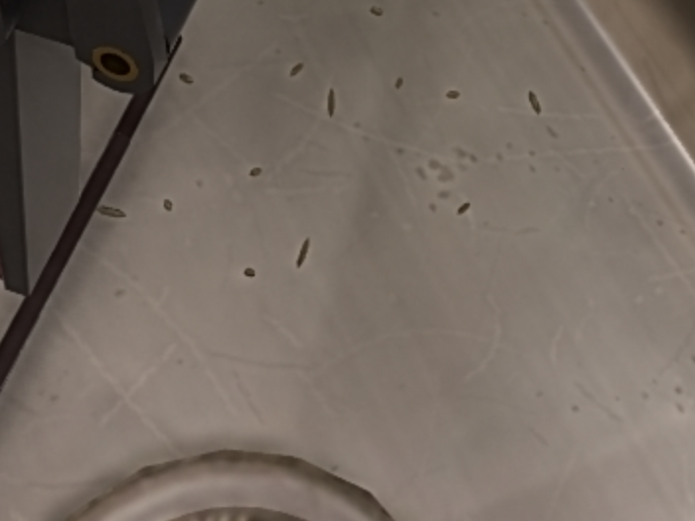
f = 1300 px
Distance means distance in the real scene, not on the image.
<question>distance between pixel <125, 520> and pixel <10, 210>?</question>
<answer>13 centimetres</answer>
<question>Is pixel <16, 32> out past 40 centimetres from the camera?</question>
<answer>No</answer>
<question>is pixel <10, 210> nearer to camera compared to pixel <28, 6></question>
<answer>No</answer>
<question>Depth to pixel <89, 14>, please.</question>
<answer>15 centimetres</answer>
